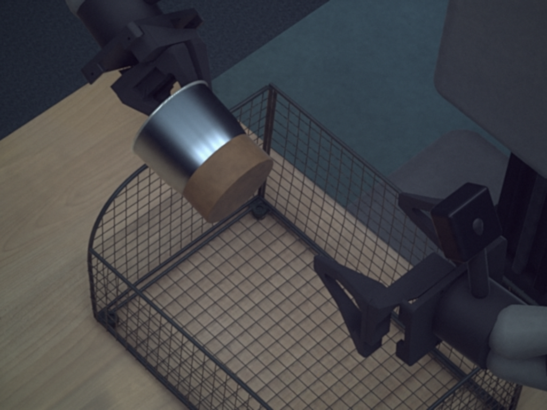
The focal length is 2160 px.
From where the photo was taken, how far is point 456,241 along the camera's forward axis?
1.492 m

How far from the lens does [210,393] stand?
1767 millimetres

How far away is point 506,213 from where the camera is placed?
7.469ft

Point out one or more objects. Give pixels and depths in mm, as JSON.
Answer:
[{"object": "black wire basket", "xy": [258, 205], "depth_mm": 1948}, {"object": "silver steel cup", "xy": [178, 138], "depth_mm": 1622}]

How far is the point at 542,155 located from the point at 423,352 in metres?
0.446

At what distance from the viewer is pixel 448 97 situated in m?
2.031

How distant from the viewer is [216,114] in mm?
1633

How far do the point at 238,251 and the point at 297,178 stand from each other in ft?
0.279

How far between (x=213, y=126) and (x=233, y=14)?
50.66 inches

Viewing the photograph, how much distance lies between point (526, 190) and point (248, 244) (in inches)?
17.34

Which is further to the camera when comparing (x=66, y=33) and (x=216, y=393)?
(x=66, y=33)

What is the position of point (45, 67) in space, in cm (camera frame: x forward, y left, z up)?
(281.6, 29.7, 17.9)

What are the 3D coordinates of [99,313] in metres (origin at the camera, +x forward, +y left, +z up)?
(1.869, 0.151, -0.094)

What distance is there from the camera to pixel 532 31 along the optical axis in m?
1.883

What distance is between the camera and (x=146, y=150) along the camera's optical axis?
1.639m

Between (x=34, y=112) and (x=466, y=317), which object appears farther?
(x=34, y=112)

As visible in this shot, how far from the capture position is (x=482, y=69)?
1.968m

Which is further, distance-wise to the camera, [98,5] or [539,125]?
[539,125]
